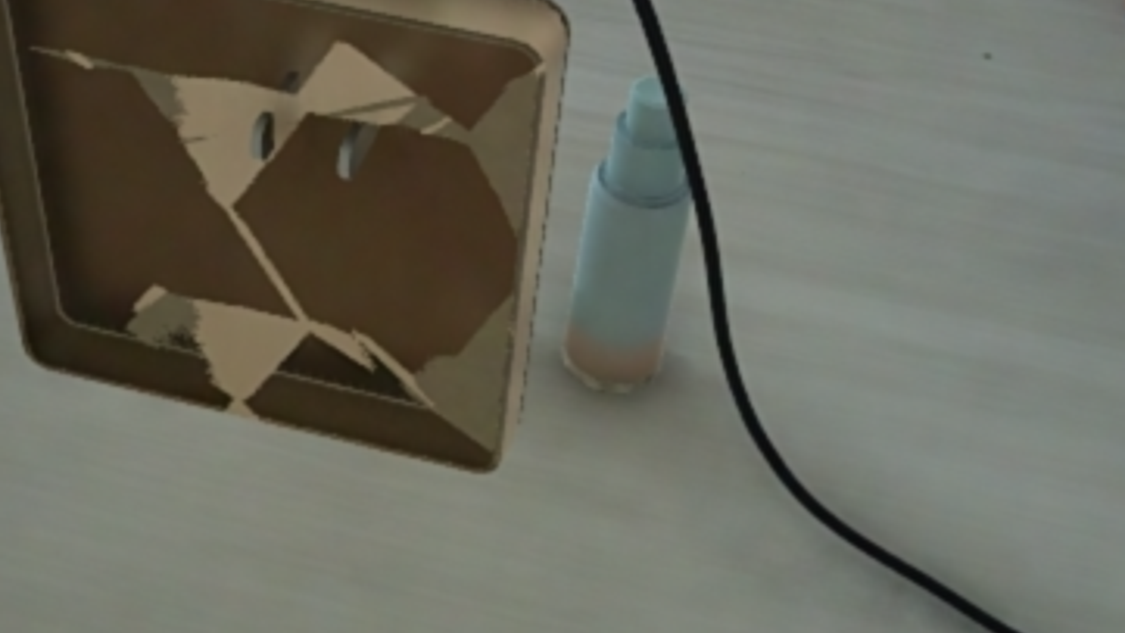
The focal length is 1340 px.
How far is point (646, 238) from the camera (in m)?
0.416
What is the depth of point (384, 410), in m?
0.232
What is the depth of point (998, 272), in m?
0.525
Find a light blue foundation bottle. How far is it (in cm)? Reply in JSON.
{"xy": [649, 194], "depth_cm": 41.1}
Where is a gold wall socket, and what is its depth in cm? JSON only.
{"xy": [216, 316], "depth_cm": 21.6}
